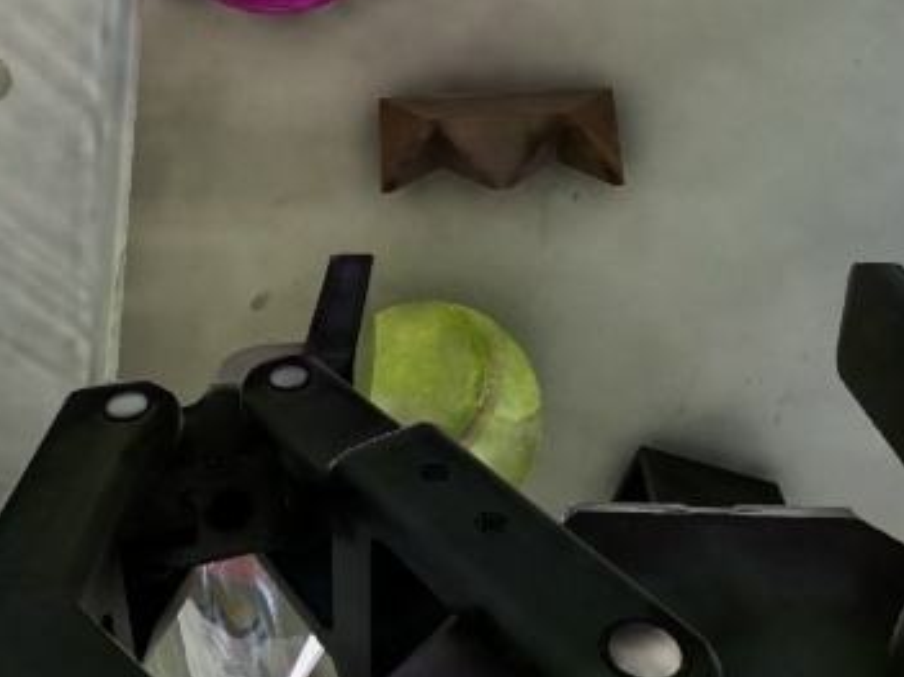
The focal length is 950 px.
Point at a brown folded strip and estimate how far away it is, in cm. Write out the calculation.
Pixel: (585, 129)
Endpoints: (381, 145), (617, 135)
Span in the image = √((617 - 381)² + (145 - 135)²) = 236 px
Physical span ≈ 6.3 cm
Depth = focal length × physical span / span in the image = 950 × 6.3 / 236 = 25.4 cm
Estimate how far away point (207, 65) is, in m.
0.262
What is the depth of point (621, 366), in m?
0.296
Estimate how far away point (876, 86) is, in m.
0.257
